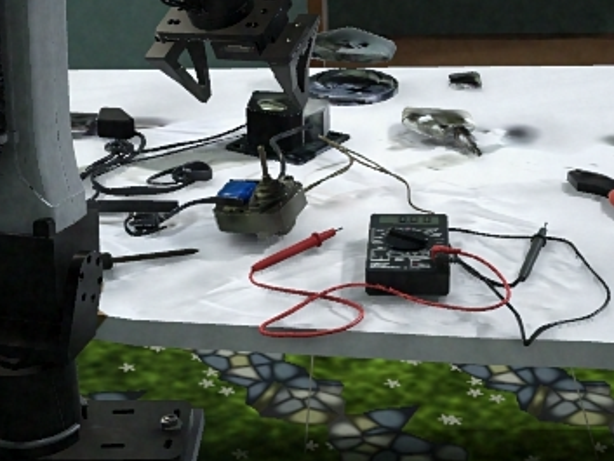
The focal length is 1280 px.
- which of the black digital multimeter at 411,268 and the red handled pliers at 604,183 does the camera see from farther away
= red handled pliers
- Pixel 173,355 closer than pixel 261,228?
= no
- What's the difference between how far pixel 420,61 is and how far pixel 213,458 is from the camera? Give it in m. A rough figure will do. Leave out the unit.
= 0.8
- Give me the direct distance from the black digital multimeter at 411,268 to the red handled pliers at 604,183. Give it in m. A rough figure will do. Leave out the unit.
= 0.3
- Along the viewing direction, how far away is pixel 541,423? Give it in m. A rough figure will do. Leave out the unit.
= 1.8
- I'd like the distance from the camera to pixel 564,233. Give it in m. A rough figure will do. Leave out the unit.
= 1.2
